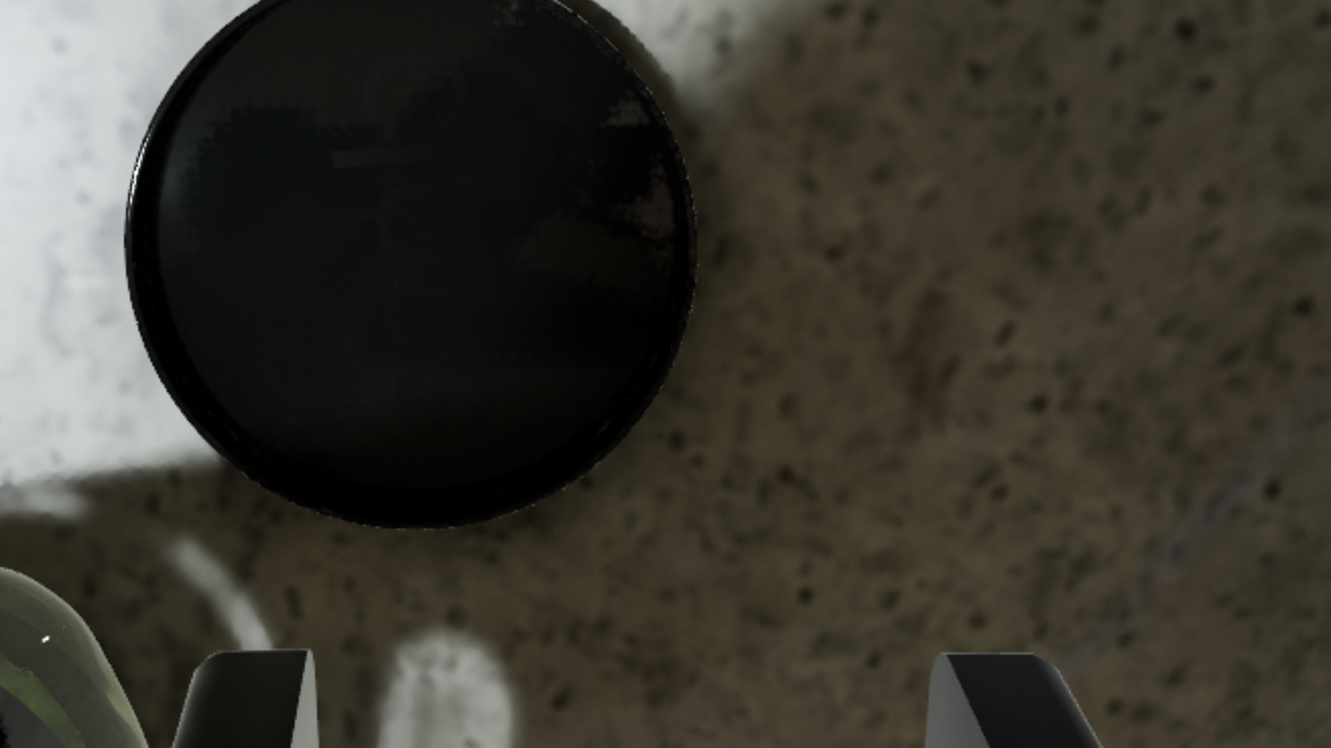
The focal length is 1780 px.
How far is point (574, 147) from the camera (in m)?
0.240
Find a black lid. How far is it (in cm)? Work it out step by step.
Position in the image: (452, 196)
Edges: (123, 244), (696, 244)
Size in pixels = 696 − 123 = 573 px
Actual size ≈ 7.8 cm
Distance from the camera = focal length × actual size ÷ size in pixels = 1780 × 7.8 ÷ 573 = 24.2 cm
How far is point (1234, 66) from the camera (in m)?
0.239
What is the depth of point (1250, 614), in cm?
26.6
